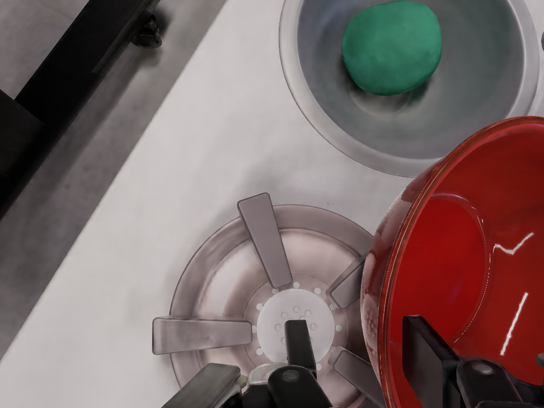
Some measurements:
distance from camera to the green ball seen at (x=390, y=51)? Approximately 11.4 inches.
I'd like the distance from the camera to the surface at (x=502, y=310). Approximately 10.3 inches.
Find the depth of the surface at (x=127, y=247). Approximately 9.9 inches.
Compare the depth of the surface at (x=123, y=123) and the surface at (x=388, y=358). Which is farther? The surface at (x=123, y=123).
The surface at (x=472, y=122) is how far from the camera? Approximately 12.3 inches.
Need to know the nearer one: the surface at (x=219, y=34) or the surface at (x=498, y=130). The surface at (x=498, y=130).
